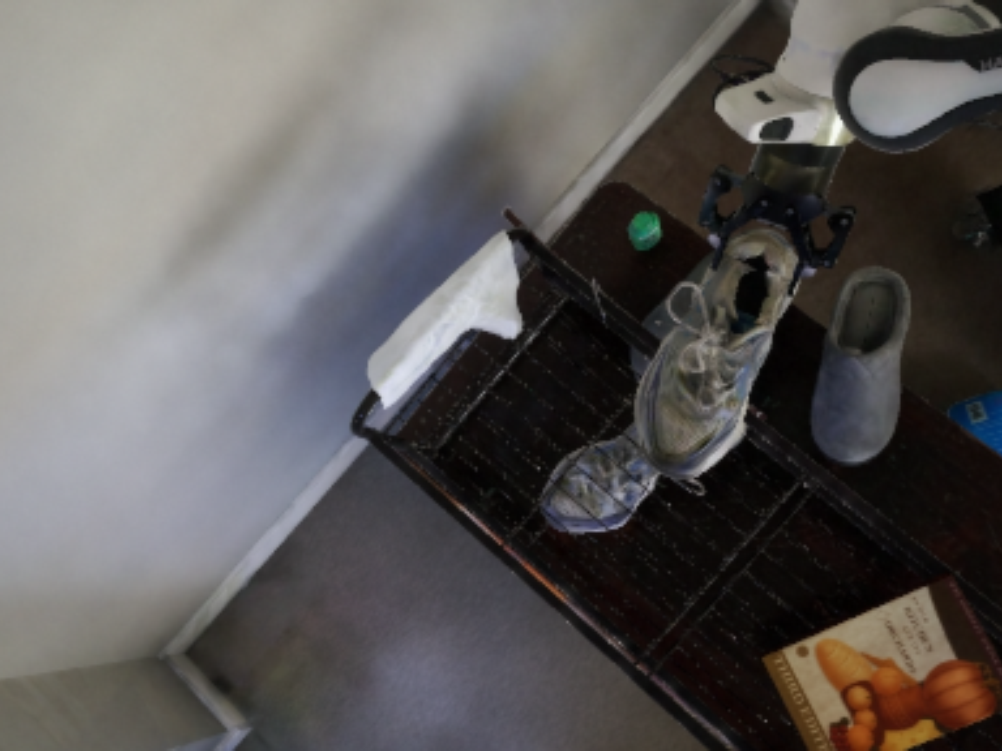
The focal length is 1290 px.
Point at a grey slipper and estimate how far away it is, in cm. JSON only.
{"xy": [849, 368], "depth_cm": 156.9}
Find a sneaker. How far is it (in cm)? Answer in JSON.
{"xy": [705, 379], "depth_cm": 129.3}
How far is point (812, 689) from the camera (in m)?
1.290
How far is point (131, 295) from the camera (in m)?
1.521
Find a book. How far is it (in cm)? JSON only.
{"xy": [851, 676], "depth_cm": 128.1}
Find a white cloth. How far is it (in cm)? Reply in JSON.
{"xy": [450, 314], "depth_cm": 138.2}
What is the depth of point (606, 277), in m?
1.752
